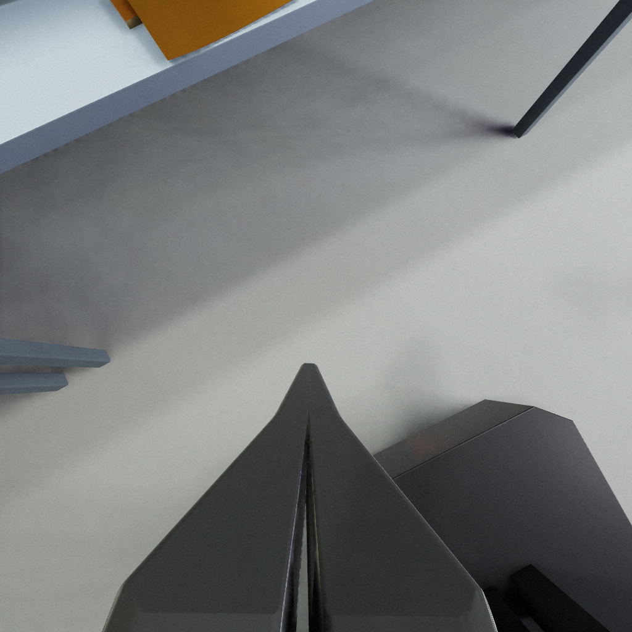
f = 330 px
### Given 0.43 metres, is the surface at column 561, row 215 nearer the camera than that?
no

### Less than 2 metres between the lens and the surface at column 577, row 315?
yes

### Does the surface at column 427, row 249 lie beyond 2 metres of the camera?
no

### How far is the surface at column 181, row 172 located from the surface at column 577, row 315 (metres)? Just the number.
1.315

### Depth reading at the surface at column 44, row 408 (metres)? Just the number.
0.929

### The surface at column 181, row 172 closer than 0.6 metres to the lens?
no

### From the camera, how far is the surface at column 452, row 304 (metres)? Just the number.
1.004

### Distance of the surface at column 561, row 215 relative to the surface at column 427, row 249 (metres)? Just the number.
0.459

